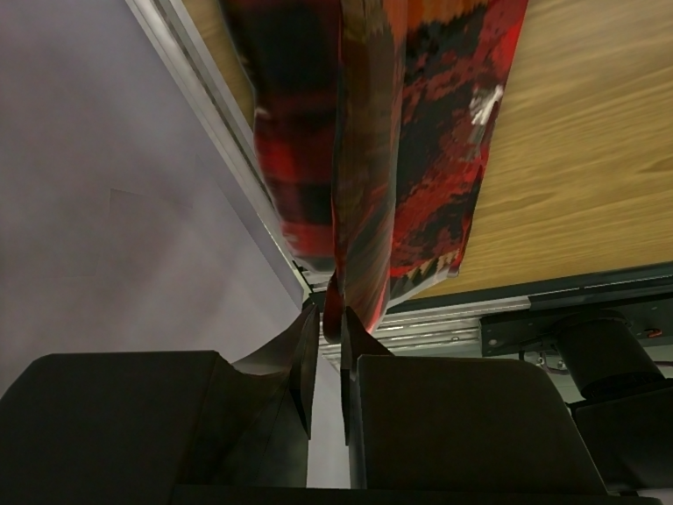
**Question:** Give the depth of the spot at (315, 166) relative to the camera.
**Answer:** roughly 19.9 cm

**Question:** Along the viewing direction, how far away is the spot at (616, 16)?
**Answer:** roughly 14.3 cm

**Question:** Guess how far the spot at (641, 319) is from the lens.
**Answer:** roughly 29.5 cm

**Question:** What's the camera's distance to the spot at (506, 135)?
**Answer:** roughly 18.6 cm

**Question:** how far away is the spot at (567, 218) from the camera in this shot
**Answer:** roughly 23.0 cm

